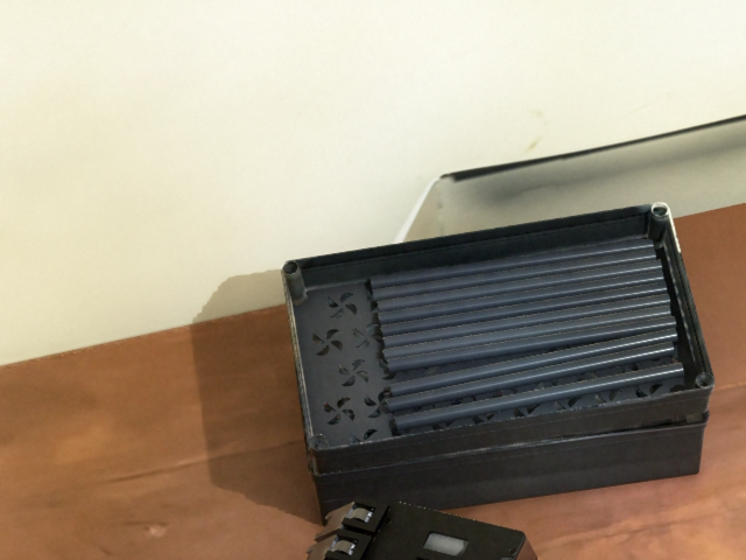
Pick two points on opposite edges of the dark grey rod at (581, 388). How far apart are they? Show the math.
Physical size ≈ 25.6 cm
Edge pixels: (395, 424), (684, 369)
Size in pixels = √((684 − 395)² + (424 − 369)²) = 294 px
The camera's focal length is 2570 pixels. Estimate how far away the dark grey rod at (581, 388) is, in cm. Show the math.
Depth = focal length × physical size ÷ size in pixels = 2570 × 25.6 ÷ 294 = 223.8 cm
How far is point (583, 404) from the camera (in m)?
2.234
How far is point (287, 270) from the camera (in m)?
2.288
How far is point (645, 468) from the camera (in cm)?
228.1
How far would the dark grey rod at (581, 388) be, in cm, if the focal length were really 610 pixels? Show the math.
Depth = focal length × physical size ÷ size in pixels = 610 × 25.6 ÷ 294 = 53.1 cm
